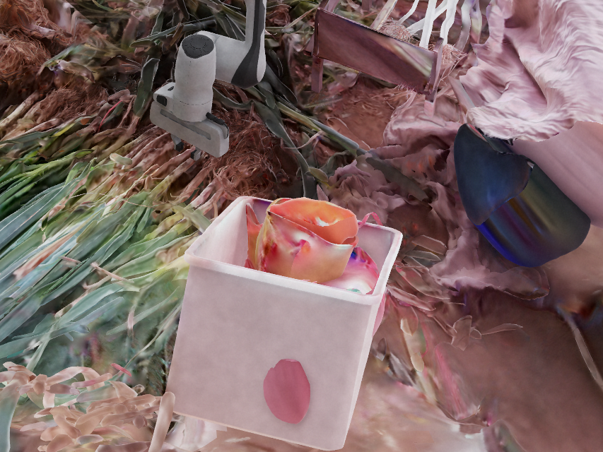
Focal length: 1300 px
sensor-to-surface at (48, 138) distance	3.0 metres
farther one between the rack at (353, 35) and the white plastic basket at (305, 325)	The rack
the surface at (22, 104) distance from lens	3.1 metres
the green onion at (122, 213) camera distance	2.9 metres
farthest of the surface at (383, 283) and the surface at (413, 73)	The surface at (413, 73)
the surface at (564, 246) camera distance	2.8 metres
